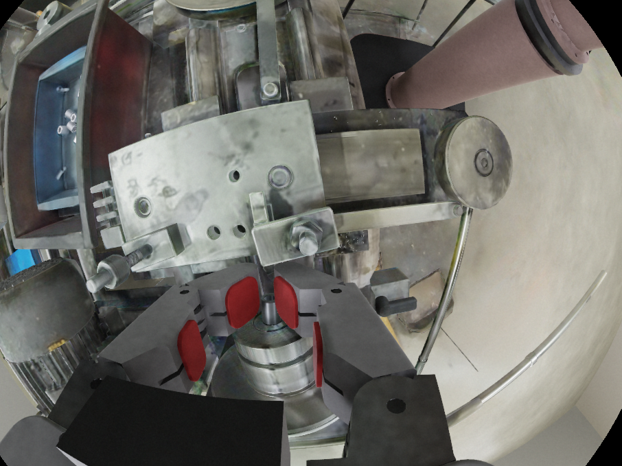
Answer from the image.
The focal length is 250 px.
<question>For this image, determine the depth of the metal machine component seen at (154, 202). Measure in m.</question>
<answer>0.177</answer>
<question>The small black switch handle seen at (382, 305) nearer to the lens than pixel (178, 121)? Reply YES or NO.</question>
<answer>NO.</answer>
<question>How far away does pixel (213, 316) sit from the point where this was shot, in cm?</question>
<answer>14.0</answer>
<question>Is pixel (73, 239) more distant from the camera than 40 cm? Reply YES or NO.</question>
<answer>NO.</answer>
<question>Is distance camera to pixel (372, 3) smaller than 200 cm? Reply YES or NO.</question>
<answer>YES.</answer>
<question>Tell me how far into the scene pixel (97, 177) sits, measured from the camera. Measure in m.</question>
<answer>0.234</answer>
